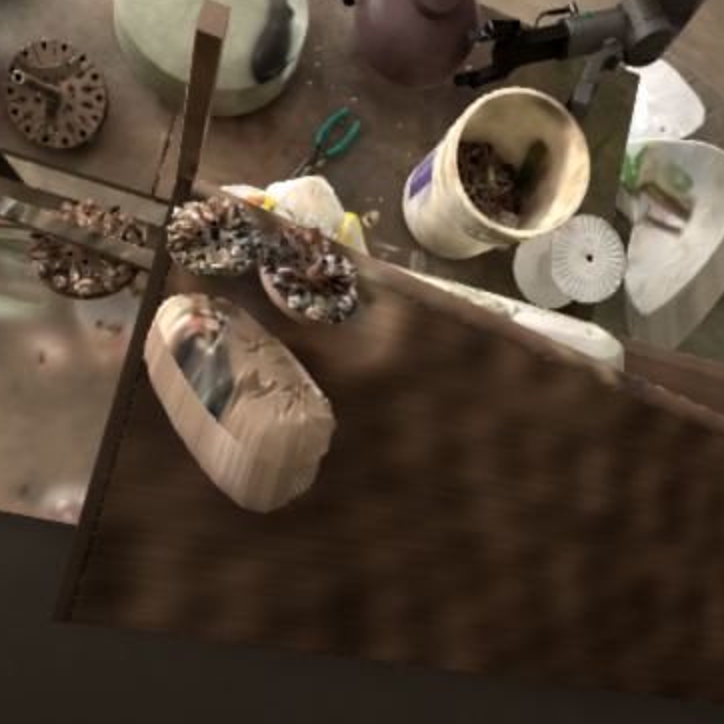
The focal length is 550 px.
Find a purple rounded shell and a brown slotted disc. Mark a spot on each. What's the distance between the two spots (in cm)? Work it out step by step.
Purple rounded shell: pixel (427, 5), depth ≈ 74.5 cm
Brown slotted disc: pixel (61, 91), depth ≈ 73.8 cm
Difference in the image plane ≈ 50.8 cm
Depth difference = 74.5 - 73.8 = 0.7 cm
Distance = √(difference in the image plane² + depth difference²) = √(50.8² + 0.7²) = 50.8 cm
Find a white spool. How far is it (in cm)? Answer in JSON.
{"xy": [595, 253], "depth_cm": 85.1}
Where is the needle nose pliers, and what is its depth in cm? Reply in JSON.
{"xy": [341, 147], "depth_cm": 85.6}
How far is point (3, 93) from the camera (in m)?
0.76
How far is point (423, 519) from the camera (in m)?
0.68
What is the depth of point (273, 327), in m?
0.64
